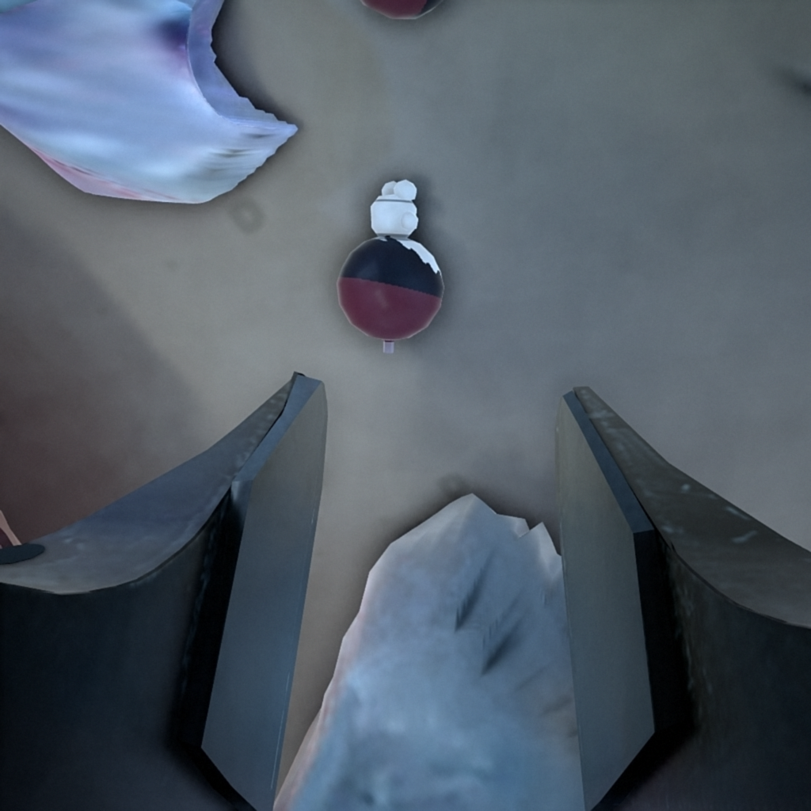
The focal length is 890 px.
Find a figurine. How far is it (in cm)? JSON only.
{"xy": [376, 295], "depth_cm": 16.5}
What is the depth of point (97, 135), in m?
0.15
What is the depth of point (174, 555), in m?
0.08
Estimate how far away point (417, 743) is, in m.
0.17
